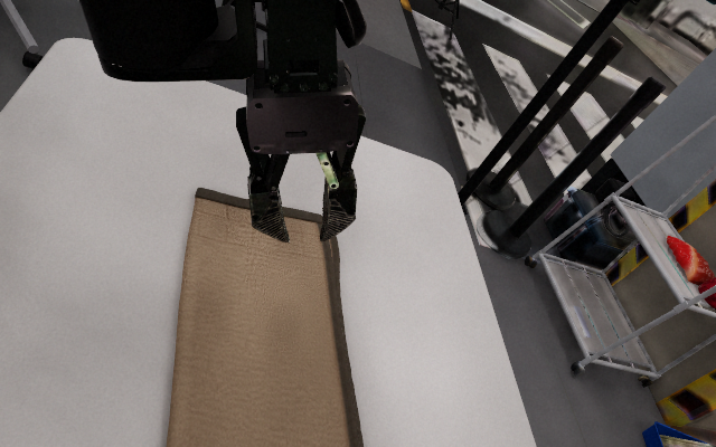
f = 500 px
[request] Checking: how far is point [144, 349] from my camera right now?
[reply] 42.0 centimetres
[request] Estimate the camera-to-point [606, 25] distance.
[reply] 177.7 centimetres
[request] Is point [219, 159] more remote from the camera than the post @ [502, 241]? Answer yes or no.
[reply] no
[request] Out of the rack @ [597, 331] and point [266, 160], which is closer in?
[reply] point [266, 160]
